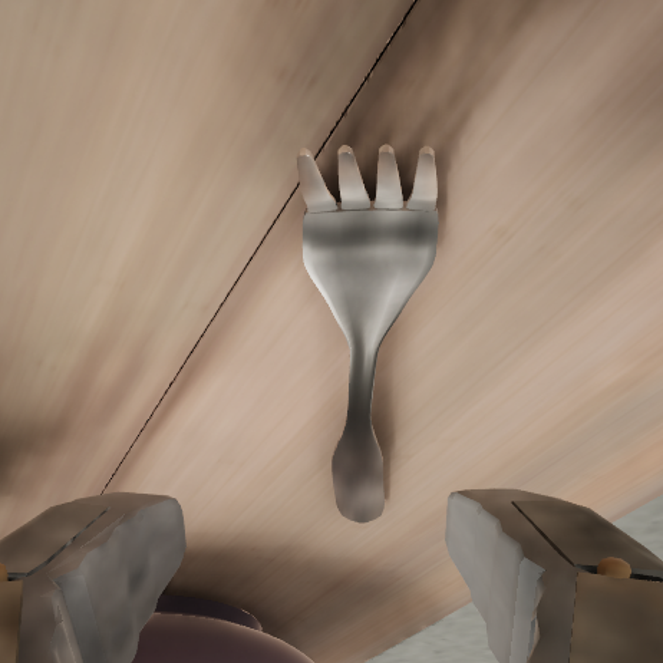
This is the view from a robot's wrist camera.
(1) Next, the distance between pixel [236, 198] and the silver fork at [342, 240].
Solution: Approximately 21 millimeters.
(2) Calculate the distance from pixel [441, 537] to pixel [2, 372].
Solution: Approximately 148 millimeters.
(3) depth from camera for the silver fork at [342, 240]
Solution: Approximately 191 millimeters.
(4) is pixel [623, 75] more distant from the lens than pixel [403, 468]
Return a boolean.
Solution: False
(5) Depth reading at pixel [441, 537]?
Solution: Approximately 321 millimeters.
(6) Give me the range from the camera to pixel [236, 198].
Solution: Approximately 186 millimeters.
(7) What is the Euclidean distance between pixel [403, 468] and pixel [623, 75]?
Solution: Approximately 144 millimeters.
